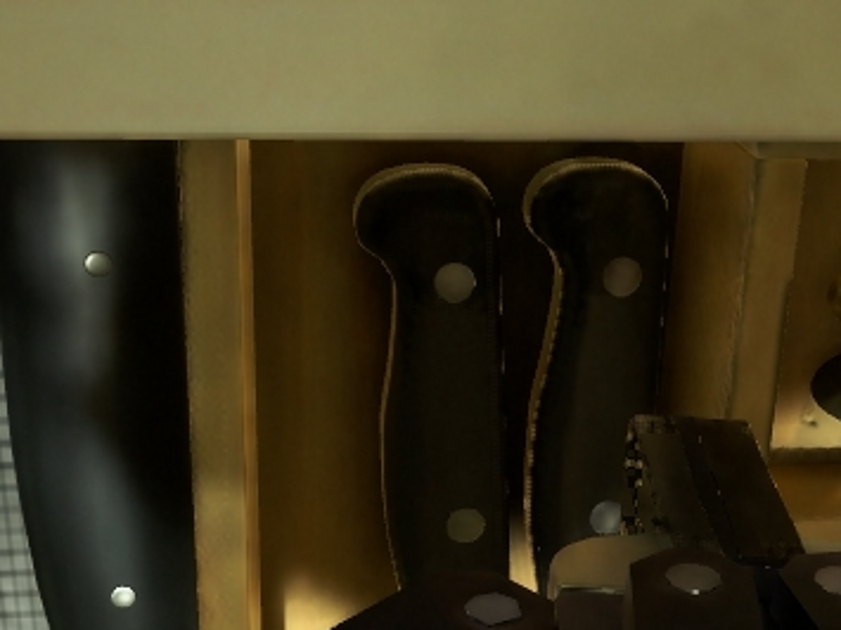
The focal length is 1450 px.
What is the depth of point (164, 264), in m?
0.213
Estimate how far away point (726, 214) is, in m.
0.190
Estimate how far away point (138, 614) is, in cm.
23.2
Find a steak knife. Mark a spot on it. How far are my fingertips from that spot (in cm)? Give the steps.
Where the fingertips would meet: at (677, 494), depth ~ 17.3 cm
Steak knife: at (420, 252), depth ~ 21.0 cm
Forward = object depth - fingertip depth = 21.0 - 17.3 = 3.7 cm
Right of the fingertips ~ -3.3 cm
Down from the fingertips ~ -3.3 cm
Straight-line distance = sqrt(forward**2 + right**2 + down**2) = sqrt(3.7**2 + (-3.3)**2 + (-3.3)**2) = 6.0 cm
